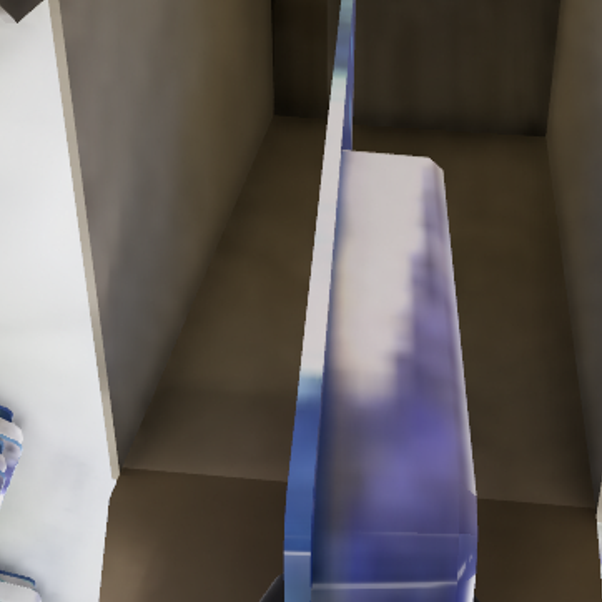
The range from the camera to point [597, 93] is 8.3in.
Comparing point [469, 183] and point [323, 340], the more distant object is point [469, 183].
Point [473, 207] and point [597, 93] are 2.9in apart.
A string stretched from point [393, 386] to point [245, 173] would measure 8.2in.
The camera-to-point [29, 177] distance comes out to 14.2in.
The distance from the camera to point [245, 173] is 11.5in.
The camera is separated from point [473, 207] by 11.1in.
